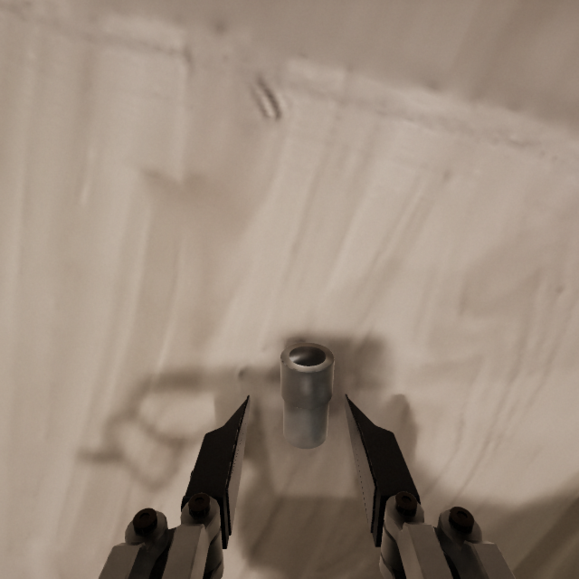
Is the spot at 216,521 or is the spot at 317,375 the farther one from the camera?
The spot at 317,375, by depth.
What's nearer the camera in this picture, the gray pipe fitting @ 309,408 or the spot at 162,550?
The spot at 162,550 is closest.
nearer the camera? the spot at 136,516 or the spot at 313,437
Closer: the spot at 136,516
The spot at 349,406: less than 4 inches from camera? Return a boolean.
False
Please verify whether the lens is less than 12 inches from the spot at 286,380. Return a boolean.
True
